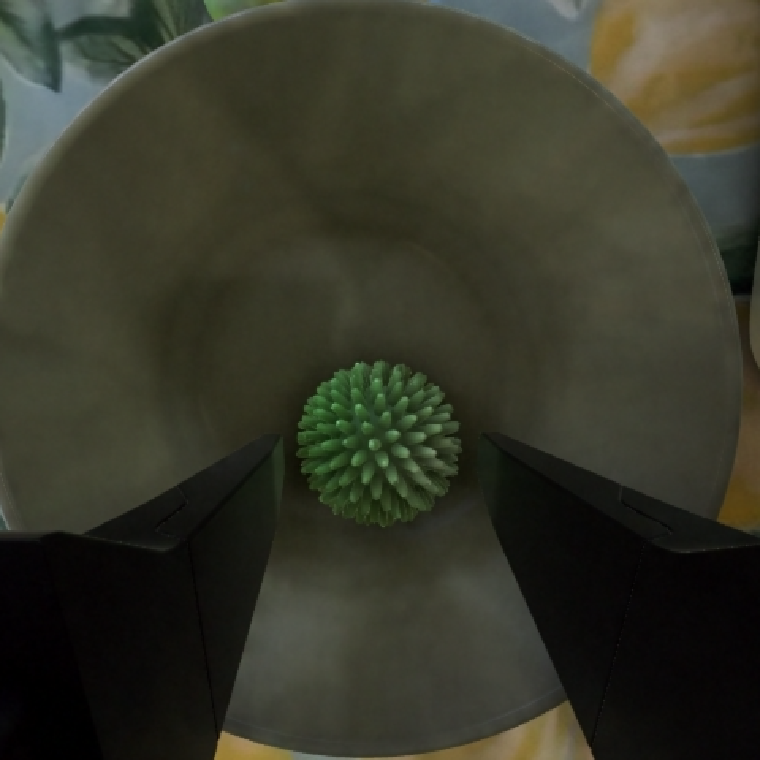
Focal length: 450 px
* **the spiky green ball width:** 4.0 centimeters.
* **the spiky green ball distance to camera:** 10.5 centimeters.
